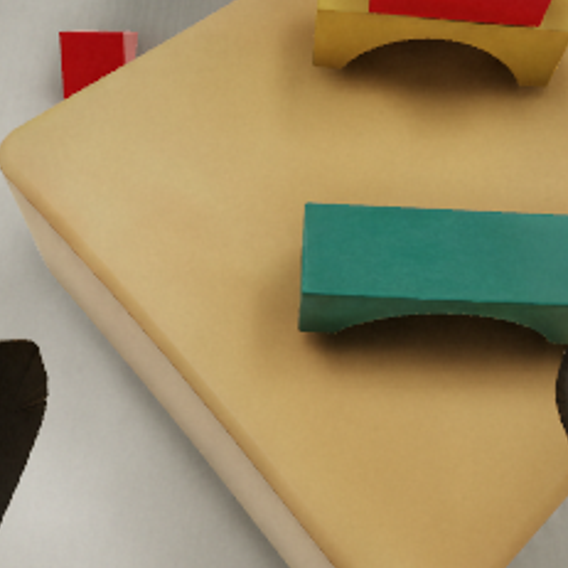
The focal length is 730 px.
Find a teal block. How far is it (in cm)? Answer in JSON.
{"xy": [495, 276], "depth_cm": 17.1}
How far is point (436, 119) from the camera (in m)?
0.224
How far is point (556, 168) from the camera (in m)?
0.217
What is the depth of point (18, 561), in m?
0.218
